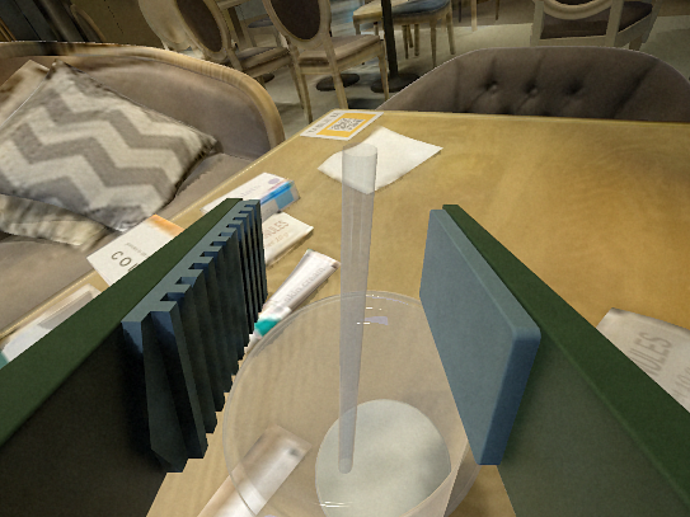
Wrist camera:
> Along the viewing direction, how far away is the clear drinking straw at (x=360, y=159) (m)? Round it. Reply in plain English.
The distance between the lens and the clear drinking straw at (x=360, y=159) is 0.07 m.
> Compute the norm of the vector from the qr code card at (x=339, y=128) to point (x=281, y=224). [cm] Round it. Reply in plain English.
From the qr code card at (x=339, y=128) to point (x=281, y=224) it is 26 cm.
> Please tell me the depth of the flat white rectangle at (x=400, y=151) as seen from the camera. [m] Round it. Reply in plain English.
The depth of the flat white rectangle at (x=400, y=151) is 0.47 m.
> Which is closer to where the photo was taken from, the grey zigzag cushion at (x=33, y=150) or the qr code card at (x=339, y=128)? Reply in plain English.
In the comparison between the grey zigzag cushion at (x=33, y=150) and the qr code card at (x=339, y=128), the closer to the camera is the qr code card.
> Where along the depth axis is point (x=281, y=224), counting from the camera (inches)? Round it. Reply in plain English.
The z-distance from the camera to point (x=281, y=224) is 16 in.
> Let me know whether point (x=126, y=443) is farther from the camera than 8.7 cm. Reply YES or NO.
NO.
